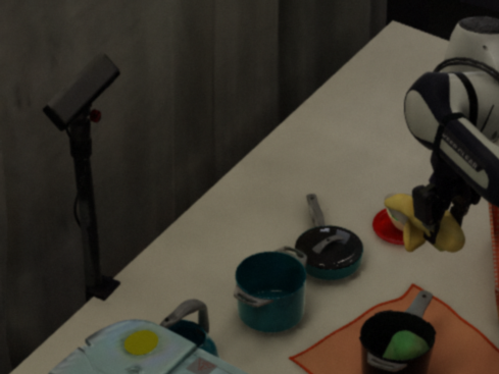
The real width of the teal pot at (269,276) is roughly 0.11 metres.
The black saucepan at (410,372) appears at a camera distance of 2.95 metres.
